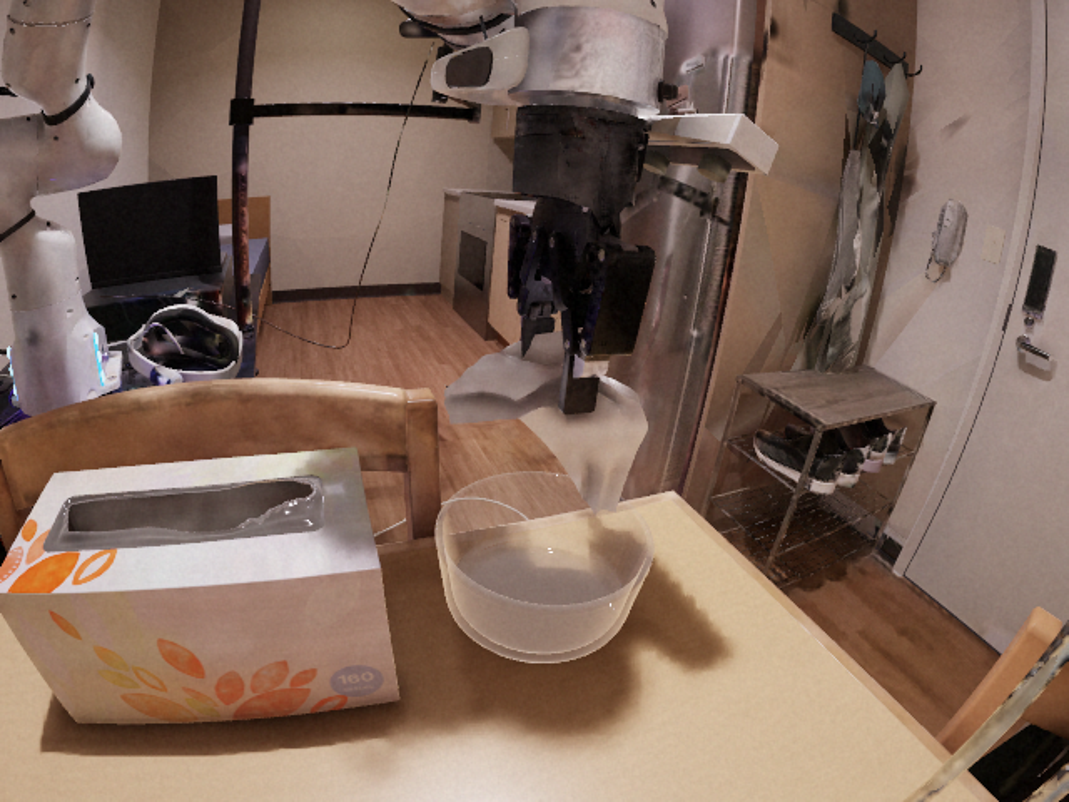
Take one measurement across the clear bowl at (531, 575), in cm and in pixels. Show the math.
Actual size ≈ 13.9 cm
Edges: (436, 525), (631, 604)
Size in pixels = √((631 - 436)² + (604 - 525)²) = 210 px
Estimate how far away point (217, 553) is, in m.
0.23
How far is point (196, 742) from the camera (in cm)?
23.1
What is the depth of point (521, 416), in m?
0.31
